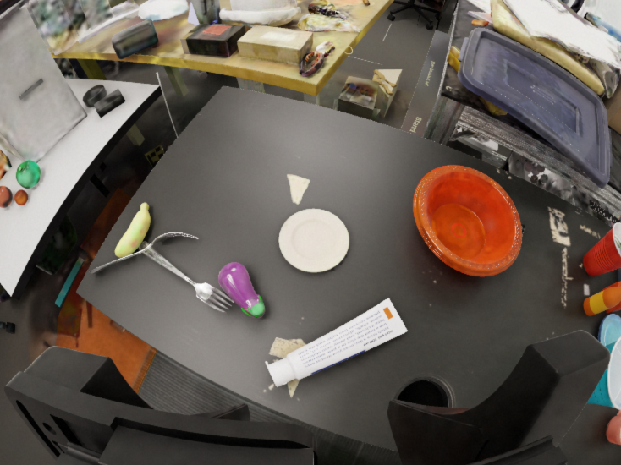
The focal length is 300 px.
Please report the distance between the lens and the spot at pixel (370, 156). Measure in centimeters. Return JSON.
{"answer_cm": 49.1}

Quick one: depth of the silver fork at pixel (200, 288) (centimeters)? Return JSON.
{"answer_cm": 38.8}

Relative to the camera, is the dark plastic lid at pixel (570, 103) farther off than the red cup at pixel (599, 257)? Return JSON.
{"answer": true}

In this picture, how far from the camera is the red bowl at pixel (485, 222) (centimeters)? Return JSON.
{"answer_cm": 42.9}

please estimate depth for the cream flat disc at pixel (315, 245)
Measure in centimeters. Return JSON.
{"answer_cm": 41.6}

